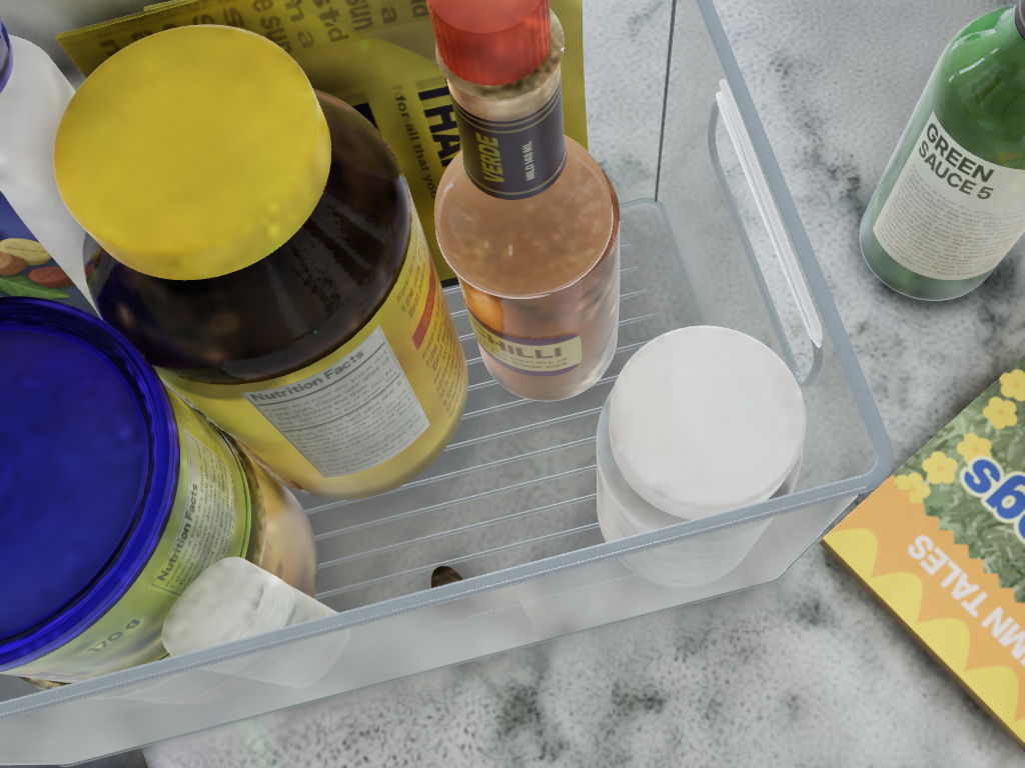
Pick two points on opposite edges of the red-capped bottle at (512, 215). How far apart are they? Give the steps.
Real size ≈ 4.9 cm
Edge pixels: (436, 237), (613, 188)
Size in pixels = √((613 − 436)² + (237 − 188)²) = 184 px
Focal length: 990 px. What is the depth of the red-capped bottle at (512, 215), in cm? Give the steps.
Distance from the camera = focal length × real size / size in pixels = 990 × 4.9 / 184 = 26.4 cm
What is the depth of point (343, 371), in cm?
24.0
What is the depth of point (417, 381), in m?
0.279
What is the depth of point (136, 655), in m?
0.248
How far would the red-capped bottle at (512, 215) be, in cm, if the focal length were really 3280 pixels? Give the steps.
Distance from the camera = focal length × real size / size in pixels = 3280 × 4.9 / 184 = 87.3 cm
